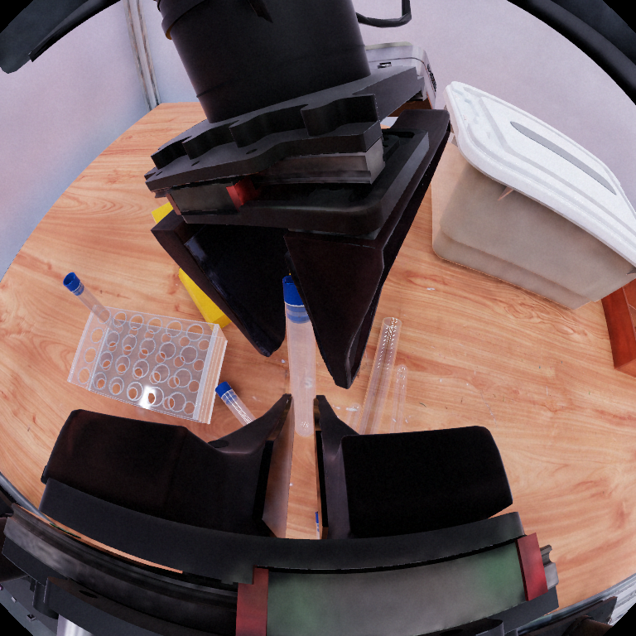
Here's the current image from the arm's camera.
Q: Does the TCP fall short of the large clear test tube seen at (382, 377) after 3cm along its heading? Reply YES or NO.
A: YES
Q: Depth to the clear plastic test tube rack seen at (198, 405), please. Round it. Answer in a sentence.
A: From where the picture was taken, the clear plastic test tube rack seen at (198, 405) is about 19cm away.
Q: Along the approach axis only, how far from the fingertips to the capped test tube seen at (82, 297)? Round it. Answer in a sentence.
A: Along the gripper's pointing direction, the capped test tube seen at (82, 297) lies ahead of the fingertips by 7cm.
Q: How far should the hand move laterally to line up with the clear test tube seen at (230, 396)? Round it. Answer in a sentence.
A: The side offset from the fingertips to the clear test tube seen at (230, 396) works out to 6cm left.
